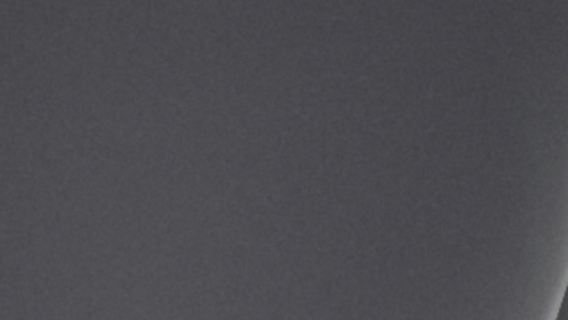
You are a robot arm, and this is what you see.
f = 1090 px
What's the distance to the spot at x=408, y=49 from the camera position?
3.8 centimeters
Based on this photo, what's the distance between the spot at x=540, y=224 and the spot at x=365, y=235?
1.2 centimeters
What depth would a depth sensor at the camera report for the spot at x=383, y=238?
4.2 centimeters
